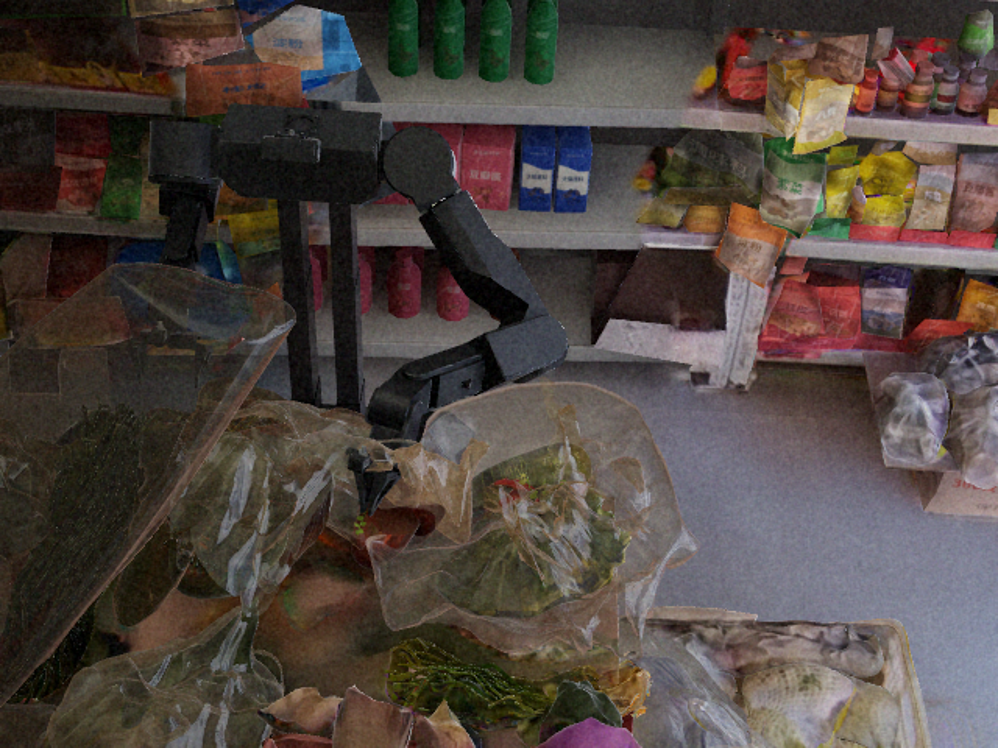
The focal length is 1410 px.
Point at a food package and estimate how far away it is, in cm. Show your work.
Location: (332, 47)
Opposite edges: (287, 9), (313, 77)
Size in the image = √((313 − 287)² + (77 − 9)²) = 73 px
True size ≈ 16.8 cm
Depth = focal length × true size ÷ size in the image = 1410 × 16.8 ÷ 73 = 324.5 cm
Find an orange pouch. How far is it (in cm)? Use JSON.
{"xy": [750, 229], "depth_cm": 336.6}
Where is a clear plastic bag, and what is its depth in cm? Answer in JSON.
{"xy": [588, 457], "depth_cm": 238.2}
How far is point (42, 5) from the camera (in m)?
3.070
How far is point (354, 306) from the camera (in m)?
2.725
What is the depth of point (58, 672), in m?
2.169
